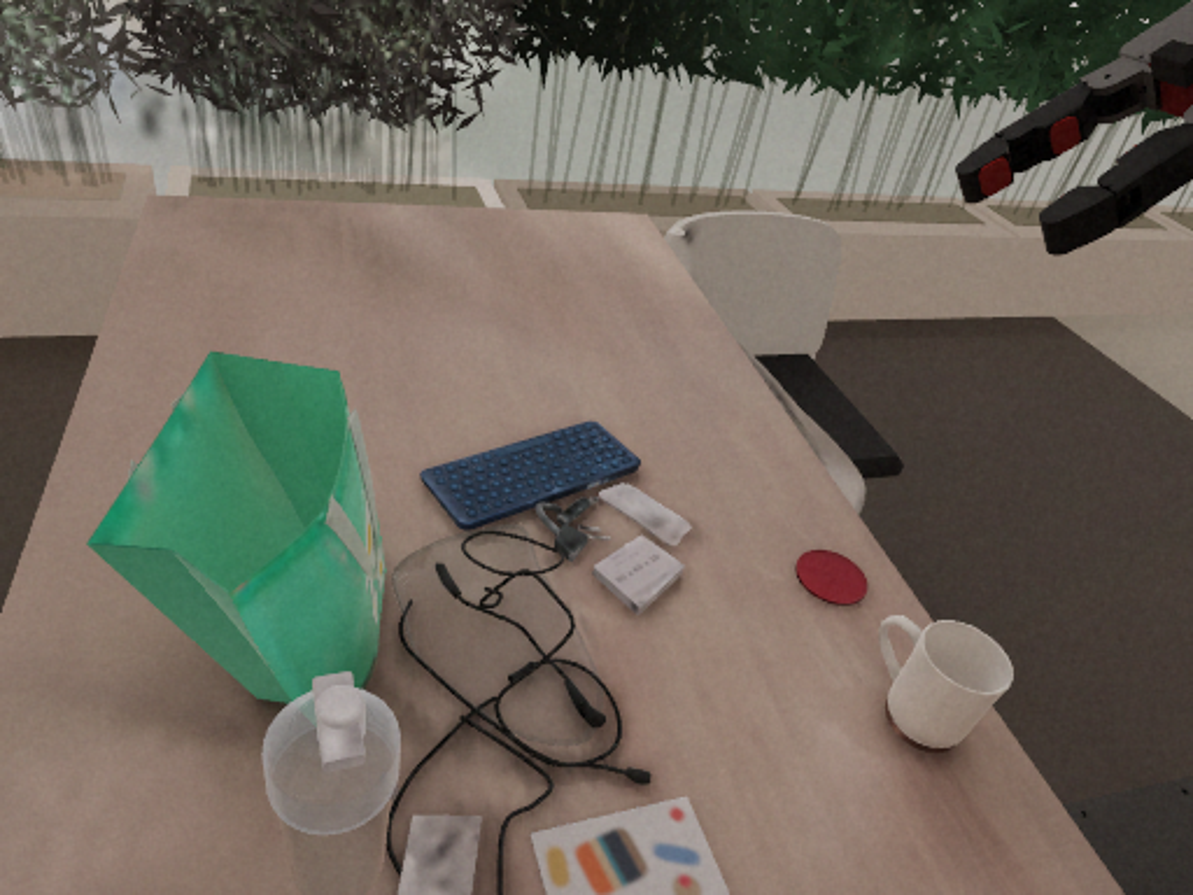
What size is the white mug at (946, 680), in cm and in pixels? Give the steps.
Physical size ≈ 12.6 cm
Edge pixels: (946, 619), (946, 749)
Size in pixels = 749 - 619 = 130 px
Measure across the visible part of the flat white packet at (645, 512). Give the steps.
Physical size ≈ 11.5 cm
Edge pixels: (608, 487), (682, 536)
Size in pixels = sqrt((682 - 608)^2 + (536 - 487)^2) = 89 px
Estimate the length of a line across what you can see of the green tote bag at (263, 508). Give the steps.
Physical size ≈ 26.0 cm
Edge pixels: (160, 431), (381, 597)
Size in pixels = sqrt((381 - 160)^2 + (597 - 431)^2) = 276 px
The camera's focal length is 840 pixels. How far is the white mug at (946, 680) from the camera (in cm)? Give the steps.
Depth = focal length * physical size / size in pixels = 840 * 12.6 / 130 = 81.4 cm
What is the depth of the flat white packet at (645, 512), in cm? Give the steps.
Depth = focal length * physical size / size in pixels = 840 * 11.5 / 89 = 108.5 cm
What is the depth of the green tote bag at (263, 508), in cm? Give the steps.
Depth = focal length * physical size / size in pixels = 840 * 26.0 / 276 = 79.1 cm
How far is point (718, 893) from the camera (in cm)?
69.8
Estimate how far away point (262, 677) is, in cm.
73.5
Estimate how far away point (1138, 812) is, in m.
1.235
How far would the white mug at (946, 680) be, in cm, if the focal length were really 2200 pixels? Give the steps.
Depth = focal length * physical size / size in pixels = 2200 * 12.6 / 130 = 213.2 cm
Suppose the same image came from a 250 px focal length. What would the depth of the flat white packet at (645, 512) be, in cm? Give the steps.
Depth = focal length * physical size / size in pixels = 250 * 11.5 / 89 = 32.3 cm
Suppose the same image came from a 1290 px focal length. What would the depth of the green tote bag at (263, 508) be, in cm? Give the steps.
Depth = focal length * physical size / size in pixels = 1290 * 26.0 / 276 = 121.5 cm
